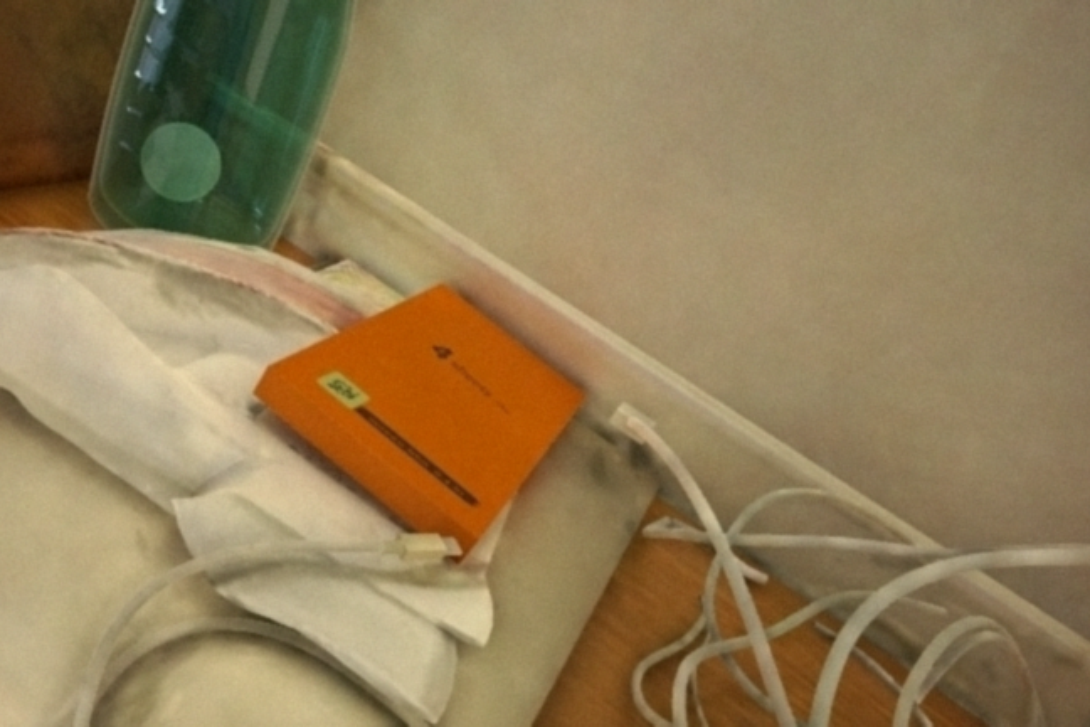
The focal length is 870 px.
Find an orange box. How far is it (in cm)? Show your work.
Position in the image: (433, 418)
Opposite edges: (338, 333), (523, 481)
Size in the image = √((523 − 338)² + (481 − 333)²) = 237 px
Real size ≈ 9.5 cm
Distance from the camera = focal length × real size / size in the image = 870 × 9.5 / 237 = 34.9 cm
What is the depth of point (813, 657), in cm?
38.8
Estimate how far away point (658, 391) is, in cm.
43.1
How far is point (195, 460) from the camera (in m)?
0.28
